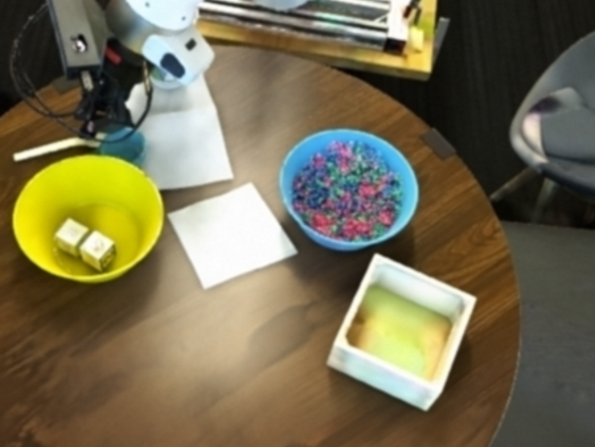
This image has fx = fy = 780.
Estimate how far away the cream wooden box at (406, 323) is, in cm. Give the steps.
Physical span ~ 14.6 cm
Edge pixels: (378, 388), (427, 276)
Span in pixels = sqrt((427 - 378)**2 + (388 - 276)**2) = 122 px
Distance = focal length * physical span / span in pixels = 780 * 14.6 / 122 = 93.3 cm
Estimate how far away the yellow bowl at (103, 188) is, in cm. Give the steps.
Physical span ~ 17.1 cm
Edge pixels: (39, 265), (137, 168)
Span in pixels = sqrt((137 - 39)**2 + (265 - 168)**2) = 138 px
Distance = focal length * physical span / span in pixels = 780 * 17.1 / 138 = 96.7 cm
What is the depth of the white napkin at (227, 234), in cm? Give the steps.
Physical span ~ 12.5 cm
Edge pixels: (186, 251), (274, 217)
Span in pixels = sqrt((274 - 186)**2 + (251 - 217)**2) = 94 px
Distance = focal length * physical span / span in pixels = 780 * 12.5 / 94 = 103.7 cm
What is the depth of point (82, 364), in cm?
91.7
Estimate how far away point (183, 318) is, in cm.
95.6
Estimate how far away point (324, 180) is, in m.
1.021
